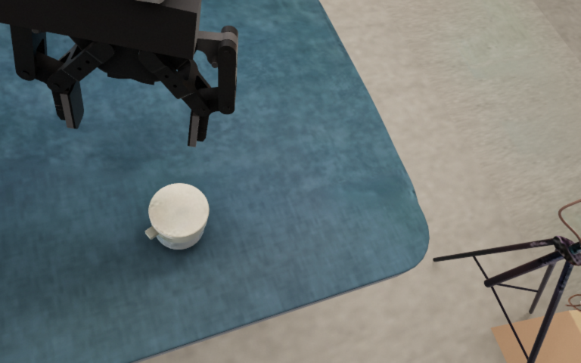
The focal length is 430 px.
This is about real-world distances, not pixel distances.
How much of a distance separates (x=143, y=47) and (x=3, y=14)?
0.193 feet

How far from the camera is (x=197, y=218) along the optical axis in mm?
395

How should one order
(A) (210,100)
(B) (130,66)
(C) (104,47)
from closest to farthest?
(C) (104,47) < (B) (130,66) < (A) (210,100)

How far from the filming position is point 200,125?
1.105 ft

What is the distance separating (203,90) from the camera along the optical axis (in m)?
0.324

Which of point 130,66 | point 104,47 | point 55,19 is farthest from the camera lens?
point 130,66

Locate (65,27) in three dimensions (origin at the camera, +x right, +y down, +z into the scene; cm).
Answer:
(-10.1, -6.9, 19.2)

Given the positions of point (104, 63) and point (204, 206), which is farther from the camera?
point (204, 206)

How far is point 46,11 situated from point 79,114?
162 mm

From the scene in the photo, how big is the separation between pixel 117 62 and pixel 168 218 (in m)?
0.154

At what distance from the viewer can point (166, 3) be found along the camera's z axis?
0.612 feet

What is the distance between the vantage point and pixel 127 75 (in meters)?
0.293

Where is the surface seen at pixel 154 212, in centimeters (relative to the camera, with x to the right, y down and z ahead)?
(-12.4, 2.9, 38.8)

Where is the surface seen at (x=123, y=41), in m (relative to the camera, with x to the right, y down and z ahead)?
(-0.078, -0.065, 0.198)

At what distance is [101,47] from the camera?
0.872 feet

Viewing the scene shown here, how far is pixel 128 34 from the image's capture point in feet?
0.640

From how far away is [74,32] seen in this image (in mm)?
194

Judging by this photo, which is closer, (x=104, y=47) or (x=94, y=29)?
(x=94, y=29)

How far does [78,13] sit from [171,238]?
0.238 m

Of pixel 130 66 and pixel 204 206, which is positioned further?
pixel 204 206

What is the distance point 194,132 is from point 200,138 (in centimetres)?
1.2

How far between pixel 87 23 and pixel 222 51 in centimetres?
10.0

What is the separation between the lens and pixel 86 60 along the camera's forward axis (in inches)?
10.86
